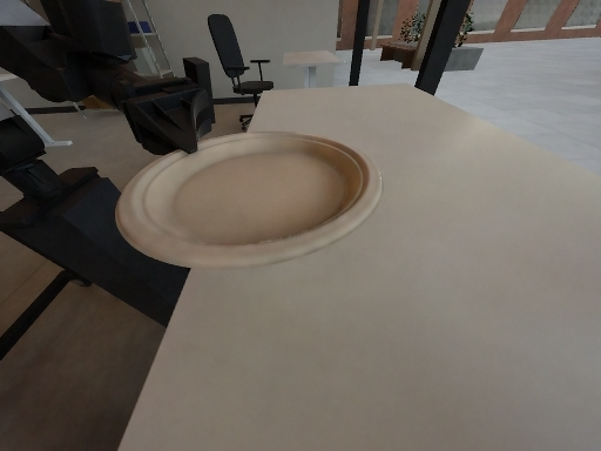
Of the two, the spot at pixel <270, 280> and the light brown plate @ <252, 199>, which is closest to the camera?
The light brown plate @ <252, 199>
Of the two, the spot at pixel <133, 303> and the spot at pixel <308, 223>, which is closest to the camera?
The spot at pixel <308, 223>
Of the two, the spot at pixel <11, 341> and the spot at pixel <73, 230>, which is closest to the camera?
The spot at pixel <73, 230>
Of the two, the spot at pixel <261, 156> and the spot at pixel <48, 291>, which is closest to the camera?
The spot at pixel <261, 156>
Give the 3D distance separating the spot at pixel <270, 280> and the light brown plate @ <252, 199>.
133 millimetres
